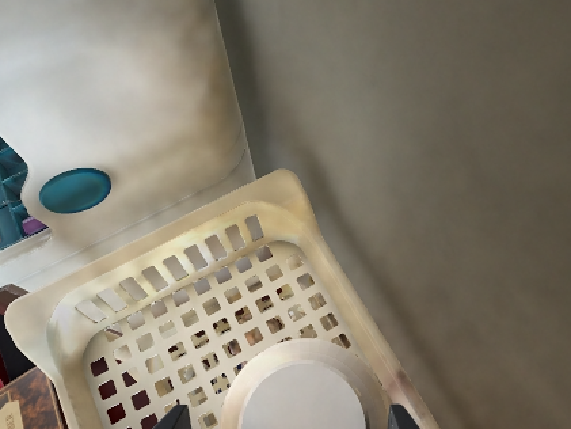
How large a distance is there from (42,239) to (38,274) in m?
0.040

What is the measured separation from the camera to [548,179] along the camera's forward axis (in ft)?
0.328

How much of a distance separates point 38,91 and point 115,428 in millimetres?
175

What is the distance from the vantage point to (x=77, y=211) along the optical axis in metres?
0.302

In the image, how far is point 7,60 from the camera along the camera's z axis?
20.5 centimetres

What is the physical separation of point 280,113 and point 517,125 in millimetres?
209

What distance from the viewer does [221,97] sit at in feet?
0.972

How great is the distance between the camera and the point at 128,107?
0.255 metres

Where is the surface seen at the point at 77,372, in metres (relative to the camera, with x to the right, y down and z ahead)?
(-0.114, 0.088, 0.263)

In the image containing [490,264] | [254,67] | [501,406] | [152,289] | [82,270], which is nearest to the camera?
[490,264]

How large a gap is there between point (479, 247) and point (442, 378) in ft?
0.408

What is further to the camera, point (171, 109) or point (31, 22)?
point (171, 109)

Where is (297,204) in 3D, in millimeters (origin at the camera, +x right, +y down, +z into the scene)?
(7, -6, 258)

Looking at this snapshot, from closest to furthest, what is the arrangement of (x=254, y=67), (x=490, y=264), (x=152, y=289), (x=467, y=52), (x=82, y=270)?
(x=467, y=52) < (x=490, y=264) < (x=82, y=270) < (x=152, y=289) < (x=254, y=67)

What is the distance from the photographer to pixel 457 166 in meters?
0.132

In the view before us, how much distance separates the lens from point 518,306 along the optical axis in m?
0.135

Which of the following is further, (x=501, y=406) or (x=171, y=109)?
(x=171, y=109)

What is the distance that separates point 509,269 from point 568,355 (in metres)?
0.027

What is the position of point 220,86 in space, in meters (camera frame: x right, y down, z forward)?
(-0.039, -0.078, 0.289)

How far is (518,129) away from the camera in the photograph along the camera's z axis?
102 mm

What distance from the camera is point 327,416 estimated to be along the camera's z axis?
115 mm

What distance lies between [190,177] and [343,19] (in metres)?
0.204
